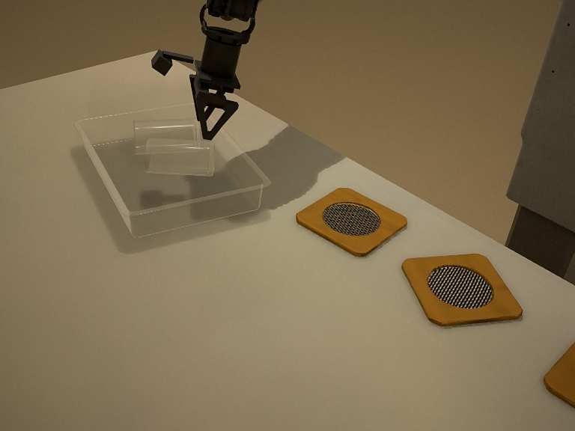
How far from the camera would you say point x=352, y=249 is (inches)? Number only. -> 41.4
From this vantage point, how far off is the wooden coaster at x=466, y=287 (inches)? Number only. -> 39.5
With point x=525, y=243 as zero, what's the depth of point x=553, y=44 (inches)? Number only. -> -7.5
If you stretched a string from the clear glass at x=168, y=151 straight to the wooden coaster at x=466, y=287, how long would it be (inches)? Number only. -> 21.4
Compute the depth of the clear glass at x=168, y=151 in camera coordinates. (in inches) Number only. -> 45.5
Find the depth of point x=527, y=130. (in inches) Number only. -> 44.6
